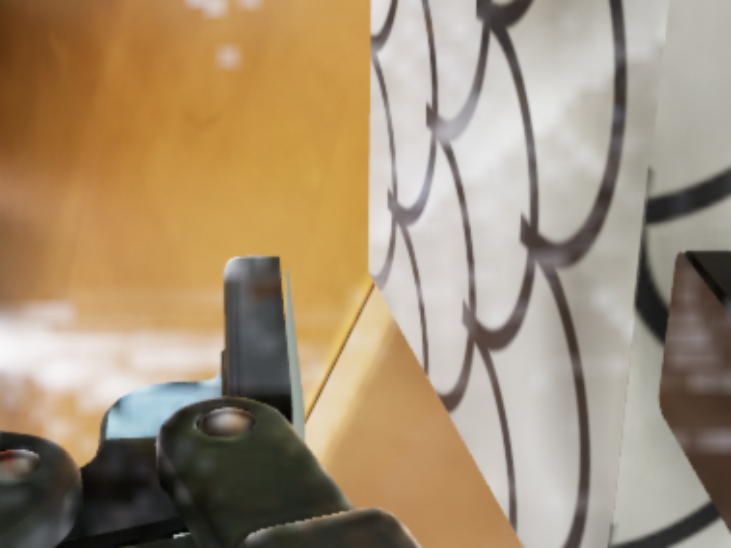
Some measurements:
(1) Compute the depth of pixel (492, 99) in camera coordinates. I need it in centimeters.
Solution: Depth: 23.0 cm.
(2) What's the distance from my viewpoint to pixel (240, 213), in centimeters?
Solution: Around 44.6 cm.
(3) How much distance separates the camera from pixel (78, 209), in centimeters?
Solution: Approximately 63.1 cm.
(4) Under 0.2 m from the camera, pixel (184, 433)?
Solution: Yes
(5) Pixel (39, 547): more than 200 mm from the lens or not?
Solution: No
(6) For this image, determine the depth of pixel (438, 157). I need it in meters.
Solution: Looks like 0.264 m.
